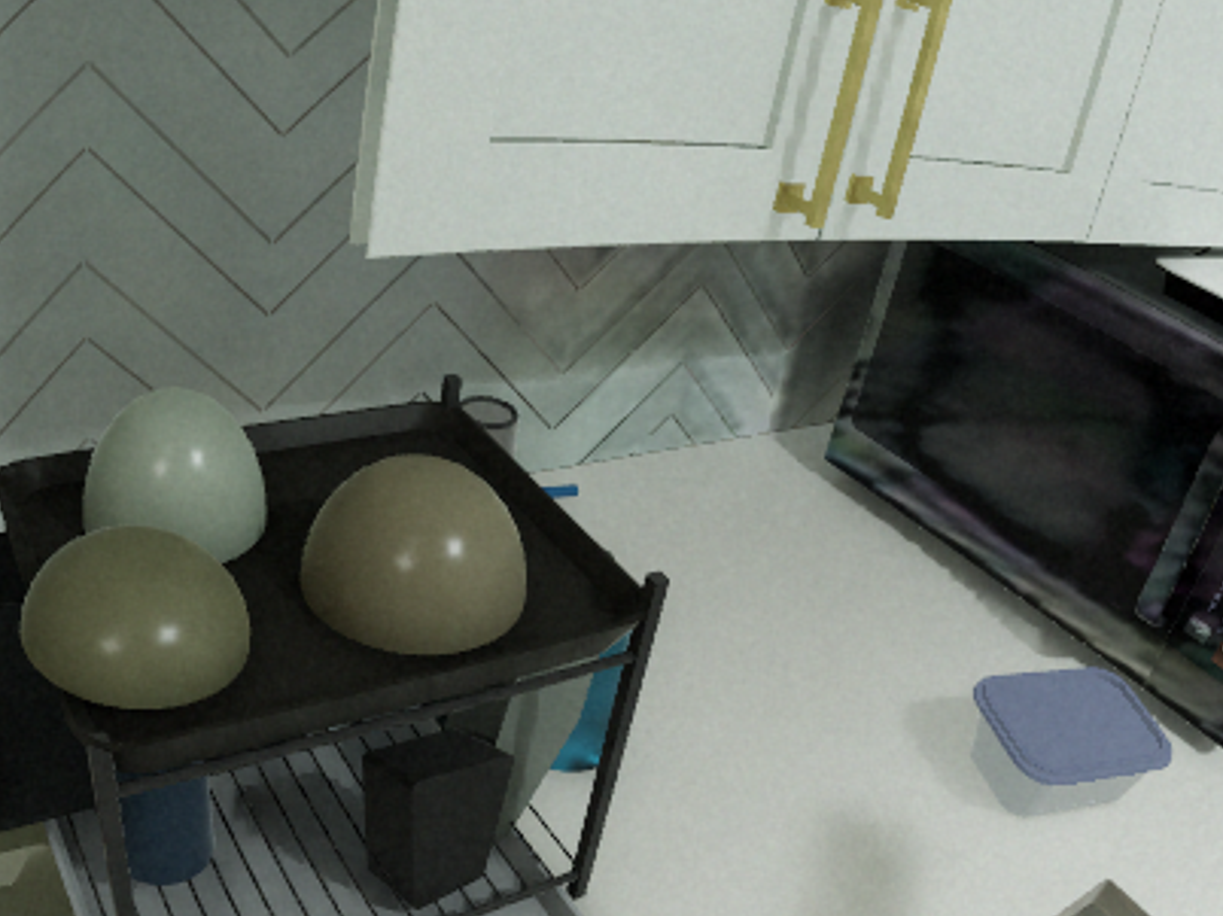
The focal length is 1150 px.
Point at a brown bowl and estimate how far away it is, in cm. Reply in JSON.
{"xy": [418, 543], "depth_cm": 50.8}
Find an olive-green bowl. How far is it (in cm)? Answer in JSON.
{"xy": [150, 604], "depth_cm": 44.4}
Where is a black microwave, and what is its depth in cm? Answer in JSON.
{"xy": [1151, 470], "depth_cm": 92.9}
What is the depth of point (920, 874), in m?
0.77
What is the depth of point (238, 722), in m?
0.44
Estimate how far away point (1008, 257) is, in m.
1.00
